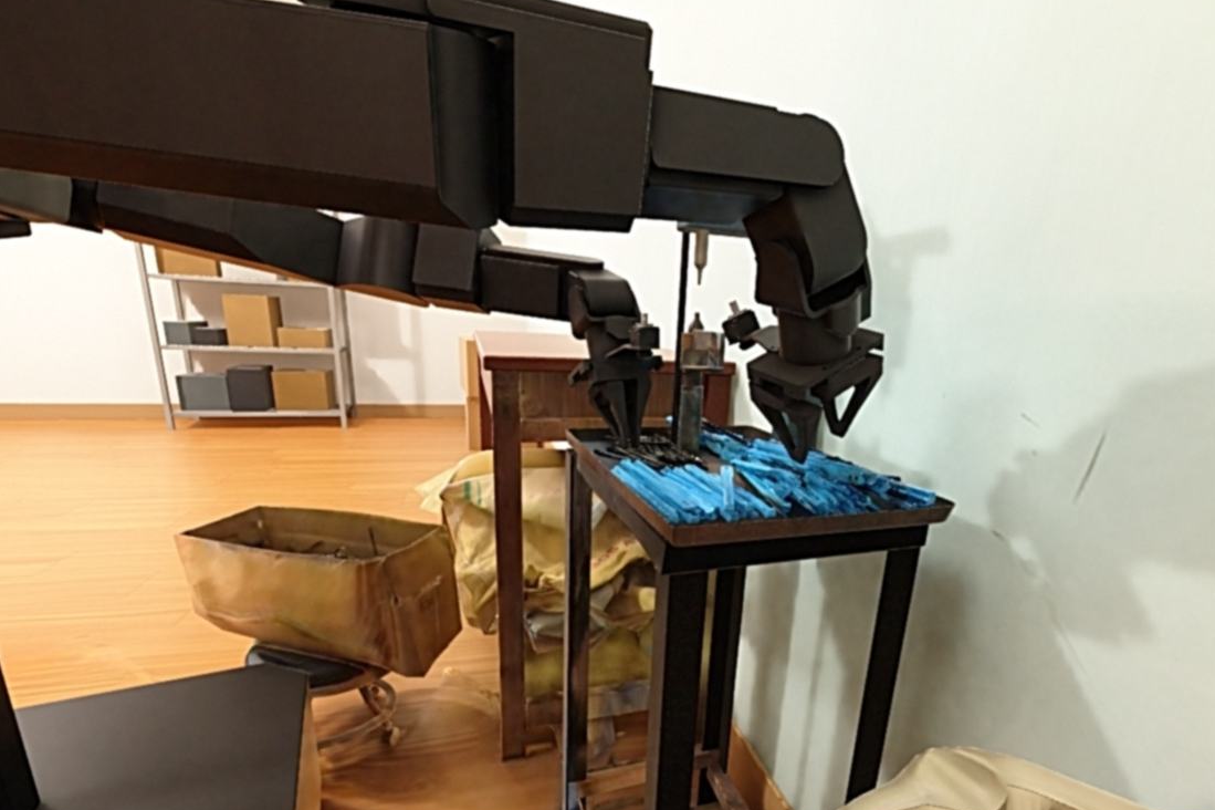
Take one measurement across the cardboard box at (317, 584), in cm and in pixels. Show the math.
True size ≈ 27.0 cm
Edge pixels: (308, 649), (329, 509)
Apparent size = √((329 - 308)² + (649 - 509)²) = 142 px
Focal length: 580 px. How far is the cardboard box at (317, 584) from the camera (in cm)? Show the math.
Depth = focal length × true size / apparent size = 580 × 27.0 / 142 = 110.3 cm
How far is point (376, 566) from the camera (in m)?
0.975
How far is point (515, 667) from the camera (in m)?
1.070
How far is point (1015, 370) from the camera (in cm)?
50.9
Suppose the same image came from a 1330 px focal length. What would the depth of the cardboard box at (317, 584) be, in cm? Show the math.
Depth = focal length × true size / apparent size = 1330 × 27.0 / 142 = 252.9 cm
